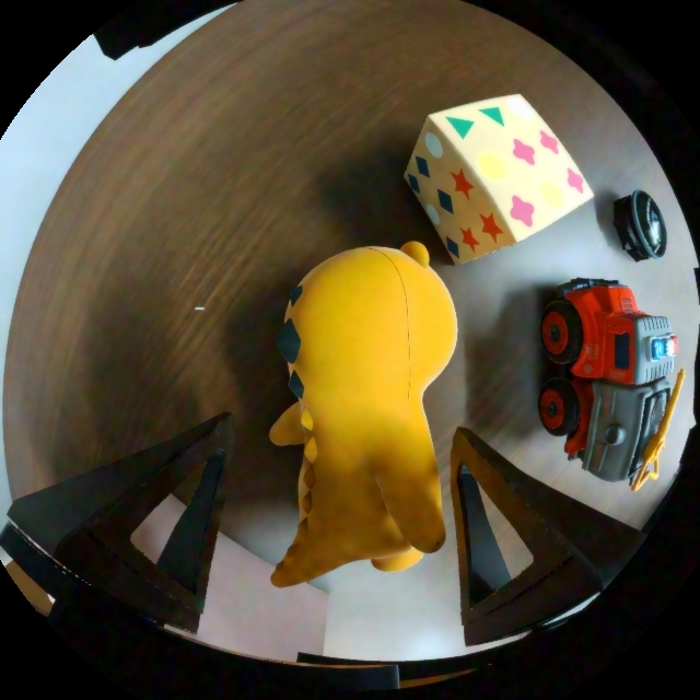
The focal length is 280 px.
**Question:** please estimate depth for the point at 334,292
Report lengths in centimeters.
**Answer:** 8.1 cm

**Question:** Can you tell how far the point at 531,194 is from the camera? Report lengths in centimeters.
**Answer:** 7.5 cm

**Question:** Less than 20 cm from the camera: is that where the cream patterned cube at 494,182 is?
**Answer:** yes

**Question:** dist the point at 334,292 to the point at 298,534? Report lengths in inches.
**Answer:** 3.9 in

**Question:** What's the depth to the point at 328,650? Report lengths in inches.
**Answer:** 6.9 in

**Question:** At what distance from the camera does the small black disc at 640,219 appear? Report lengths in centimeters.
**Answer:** 10.0 cm

